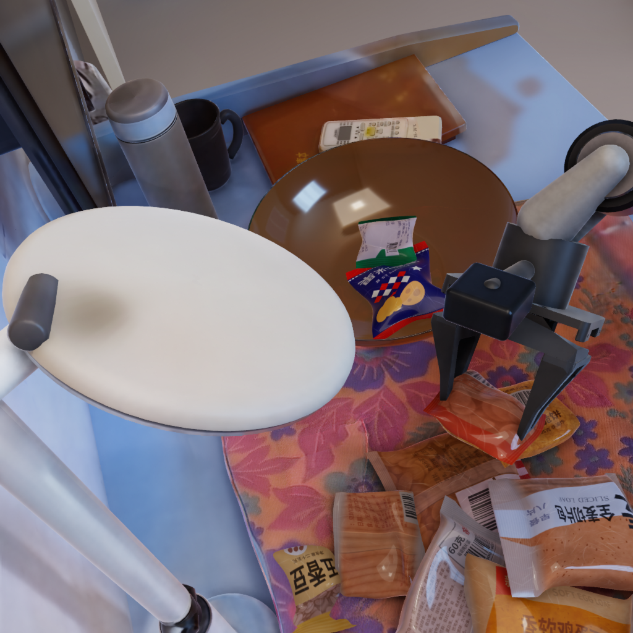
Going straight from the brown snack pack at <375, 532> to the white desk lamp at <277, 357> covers 0.369 m.
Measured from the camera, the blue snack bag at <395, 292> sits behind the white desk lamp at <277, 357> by 0.450 m.
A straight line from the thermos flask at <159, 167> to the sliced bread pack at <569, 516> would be 0.540 m long.
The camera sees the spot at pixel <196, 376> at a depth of 0.309 m.
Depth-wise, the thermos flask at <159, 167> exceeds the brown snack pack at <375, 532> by 0.178 m.
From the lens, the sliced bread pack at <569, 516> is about 0.609 m away.
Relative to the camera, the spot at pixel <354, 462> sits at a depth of 0.726 m.
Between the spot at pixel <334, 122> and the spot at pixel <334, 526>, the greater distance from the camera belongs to the spot at pixel <334, 122>.
